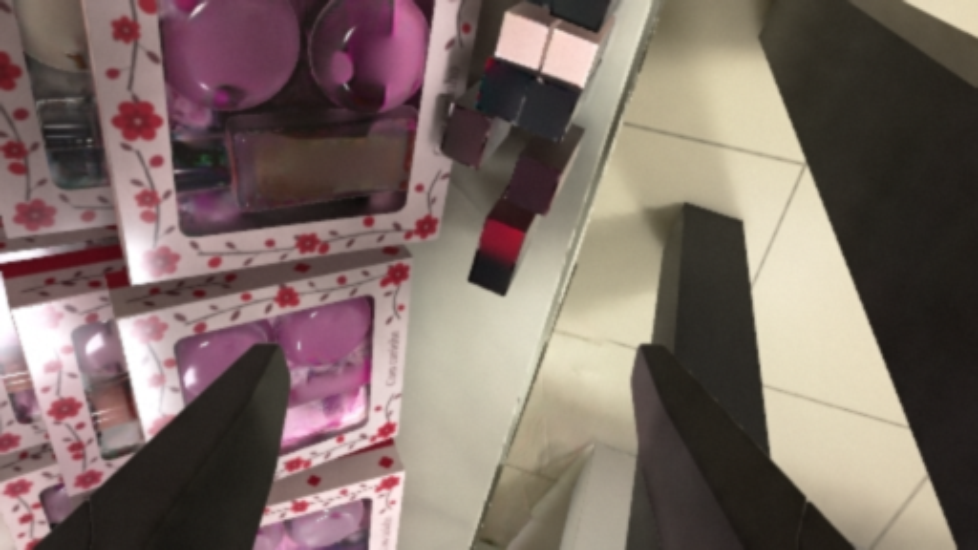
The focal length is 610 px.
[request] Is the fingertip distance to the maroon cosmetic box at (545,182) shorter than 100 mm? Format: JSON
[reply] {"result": false}
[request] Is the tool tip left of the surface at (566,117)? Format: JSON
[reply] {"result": true}
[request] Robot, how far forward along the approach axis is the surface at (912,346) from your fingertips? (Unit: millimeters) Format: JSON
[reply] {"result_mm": 166}
